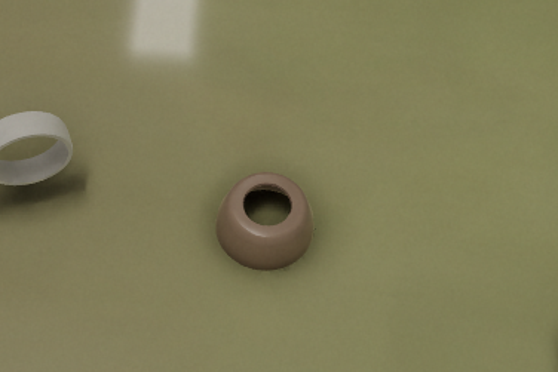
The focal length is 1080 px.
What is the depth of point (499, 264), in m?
0.418
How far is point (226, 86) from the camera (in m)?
0.446
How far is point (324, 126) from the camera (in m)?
0.441
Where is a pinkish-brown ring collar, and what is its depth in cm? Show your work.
Position in the image: (269, 254)
Endpoints: (230, 188), (300, 257)
Span in the image = √((300 - 230)² + (257 - 188)²) = 98 px
Real span ≈ 3.7 cm
Distance = focal length × real span / span in the image = 1080 × 3.7 / 98 = 40.8 cm
